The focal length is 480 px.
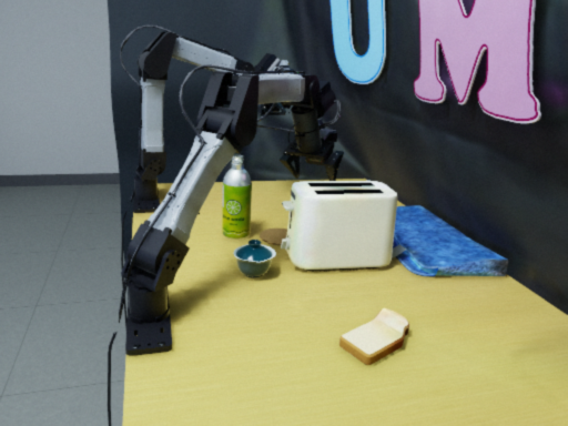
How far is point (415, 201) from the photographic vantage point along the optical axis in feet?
4.77

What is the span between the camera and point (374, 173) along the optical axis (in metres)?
1.71

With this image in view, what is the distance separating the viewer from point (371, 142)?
1532mm

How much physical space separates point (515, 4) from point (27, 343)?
6.642ft

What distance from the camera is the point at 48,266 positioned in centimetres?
255.3

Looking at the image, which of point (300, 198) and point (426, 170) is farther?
point (426, 170)

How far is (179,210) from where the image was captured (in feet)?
2.59

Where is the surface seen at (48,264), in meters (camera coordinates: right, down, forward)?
(-1.271, 0.278, 2.576)

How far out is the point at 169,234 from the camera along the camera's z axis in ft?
2.51

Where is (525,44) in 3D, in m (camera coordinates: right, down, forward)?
(0.403, -0.281, 0.799)

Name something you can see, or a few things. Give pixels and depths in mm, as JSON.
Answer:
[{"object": "white toaster", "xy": [340, 216], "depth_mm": 978}, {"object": "teacup", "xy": [244, 269], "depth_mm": 959}, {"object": "blue folded towel", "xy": [429, 236], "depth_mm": 1161}, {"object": "bread slice", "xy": [364, 344], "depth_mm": 751}, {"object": "teal teaware", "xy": [260, 251], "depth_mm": 963}]

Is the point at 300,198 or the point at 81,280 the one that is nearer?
the point at 300,198

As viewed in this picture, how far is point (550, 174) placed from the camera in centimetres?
89.0

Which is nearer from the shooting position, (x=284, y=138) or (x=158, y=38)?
(x=158, y=38)

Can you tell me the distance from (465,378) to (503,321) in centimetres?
21.1

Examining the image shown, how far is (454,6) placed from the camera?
0.93 m

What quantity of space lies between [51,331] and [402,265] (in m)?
1.61

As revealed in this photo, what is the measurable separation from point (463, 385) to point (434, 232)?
53.1 cm
